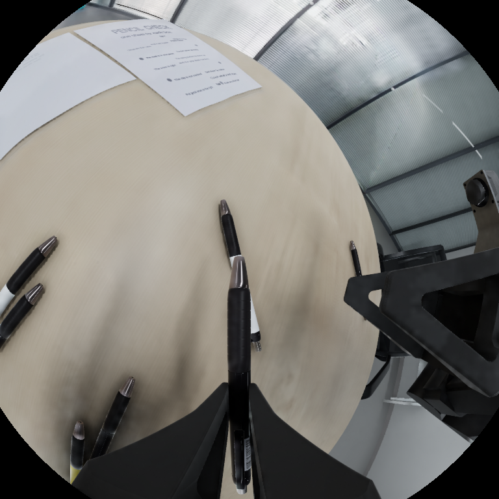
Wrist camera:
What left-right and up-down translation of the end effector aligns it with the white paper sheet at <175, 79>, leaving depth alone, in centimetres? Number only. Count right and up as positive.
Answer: (-9.1, +28.1)
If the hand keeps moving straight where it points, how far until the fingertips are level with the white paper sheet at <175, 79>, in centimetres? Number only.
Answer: 12.2
